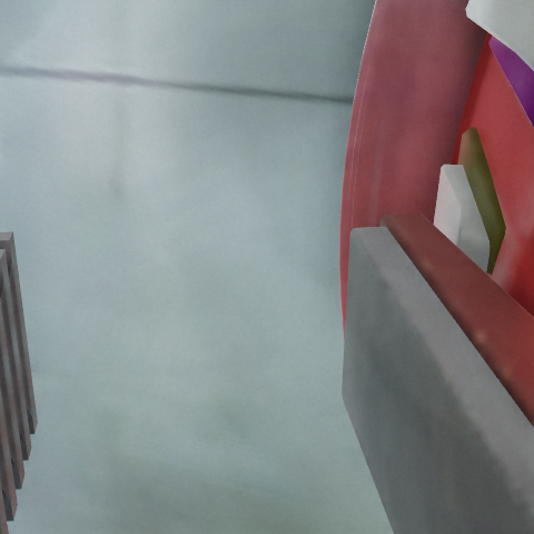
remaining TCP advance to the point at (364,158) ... 2.2 cm
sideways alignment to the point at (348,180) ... 2.0 cm right
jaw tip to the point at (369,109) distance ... 3.4 cm
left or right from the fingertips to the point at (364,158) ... right
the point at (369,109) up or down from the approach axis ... up
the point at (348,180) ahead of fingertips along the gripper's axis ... 2.2 cm
